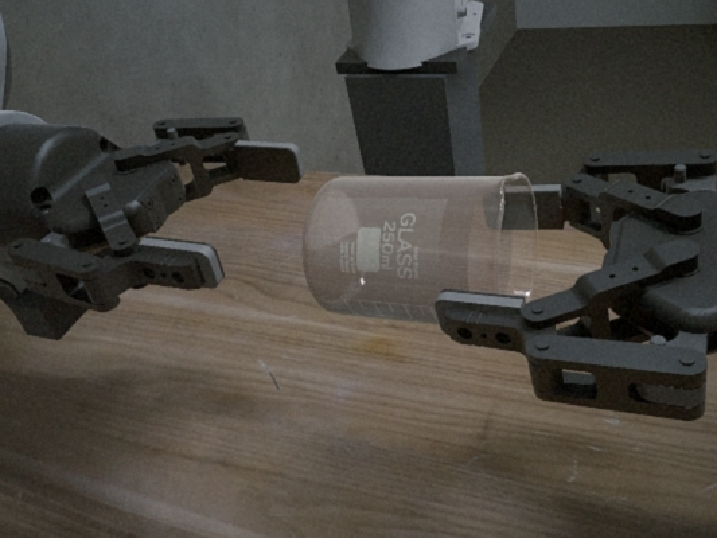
**The translucent beaker near (363, 232) vs the surface at (507, 416): is the first one farther from the camera?**
no

**From the viewpoint of this shot, is the surface at (550, 519) under 20 centimeters away?**
no

**What's the camera depth reading for the surface at (238, 537) (cm)?**
Approximately 40.9 centimeters.

**In terms of depth, which comes first from the camera: the surface at (27, 58) or the surface at (184, 182)?**
The surface at (184, 182) is closer.

**Tell me: the surface at (26, 205) or the surface at (18, 336), which is nearer the camera?**
The surface at (26, 205) is in front.

